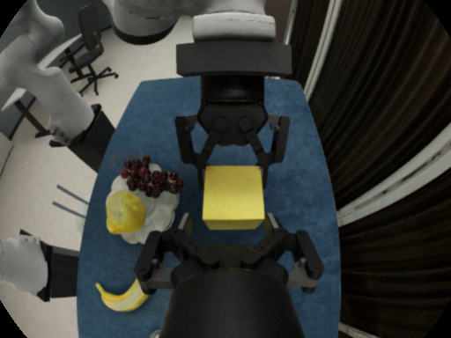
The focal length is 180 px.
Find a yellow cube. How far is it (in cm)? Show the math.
Position in the image: (242, 189)
Edges: (203, 197), (263, 197)
Apparent size = 263 - 203 = 60 px
Physical size: about 6.9 cm
Distance from the camera = focal length * physical size / apparent size = 180 * 6.9 / 60 = 20.7 cm
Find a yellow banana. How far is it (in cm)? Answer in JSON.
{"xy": [113, 300], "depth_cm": 23.4}
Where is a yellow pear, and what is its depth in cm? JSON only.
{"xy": [123, 206], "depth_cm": 25.1}
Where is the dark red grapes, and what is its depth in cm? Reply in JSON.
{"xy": [145, 179], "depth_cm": 29.5}
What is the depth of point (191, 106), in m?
0.496
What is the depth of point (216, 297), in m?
0.062
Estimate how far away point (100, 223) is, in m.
0.338
